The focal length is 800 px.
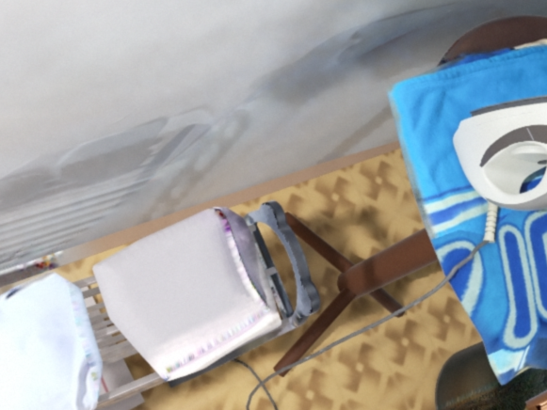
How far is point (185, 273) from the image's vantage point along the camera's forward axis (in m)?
1.120

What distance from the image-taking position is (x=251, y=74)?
45.98 inches

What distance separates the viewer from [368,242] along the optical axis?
2.088m

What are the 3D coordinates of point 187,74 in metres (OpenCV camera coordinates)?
(-0.111, -0.170, 1.056)

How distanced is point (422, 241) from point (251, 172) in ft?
1.535

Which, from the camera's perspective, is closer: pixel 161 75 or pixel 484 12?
pixel 161 75

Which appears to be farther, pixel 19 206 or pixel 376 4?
pixel 19 206

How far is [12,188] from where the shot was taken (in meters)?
1.195

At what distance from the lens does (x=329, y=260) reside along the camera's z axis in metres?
1.851

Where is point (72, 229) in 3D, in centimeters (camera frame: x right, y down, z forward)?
(-39.2, 4.9, 160.4)

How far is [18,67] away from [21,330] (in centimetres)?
34.1

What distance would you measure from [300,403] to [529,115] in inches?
42.75

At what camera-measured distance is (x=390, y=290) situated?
6.778 feet

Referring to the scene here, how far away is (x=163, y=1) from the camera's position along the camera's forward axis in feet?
2.706

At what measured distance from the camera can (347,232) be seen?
2.070 metres

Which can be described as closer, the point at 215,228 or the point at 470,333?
the point at 215,228

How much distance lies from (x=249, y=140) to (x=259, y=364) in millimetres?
580

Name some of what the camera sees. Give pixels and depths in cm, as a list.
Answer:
- folded pale pink garment (158, 285): 110.0 cm
- folded white garment (10, 350): 98.4 cm
- grey iron cord (426, 295): 106.7 cm
